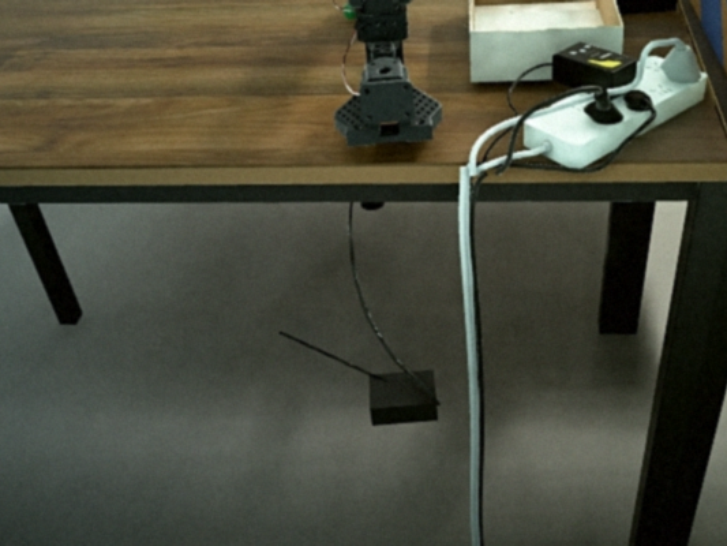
How distant is the white plug at 677,71 from the spot at pixel 572,427? Round it. Answer in a sentence. The estimated distance from the white plug at 677,71 to the spot at pixel 572,427 is 3 feet.
For the spot at pixel 572,427 and the white plug at 677,71, which is farther from the camera? Answer in a sentence. Between the spot at pixel 572,427 and the white plug at 677,71, the one lying at greater depth is the spot at pixel 572,427.
How far off is the spot at pixel 704,93 from whoever took this picture? Round it. Answer in a sentence. Looking through the camera, the spot at pixel 704,93 is about 3 feet away.
What's the camera depth reading for the spot at pixel 289,315? Round it. Answer in a sentence. Looking through the camera, the spot at pixel 289,315 is about 6 feet away.
Camera distance of the spot at pixel 457,205? Round it. Answer in a sentence. The camera depth at the spot at pixel 457,205 is 7 feet.
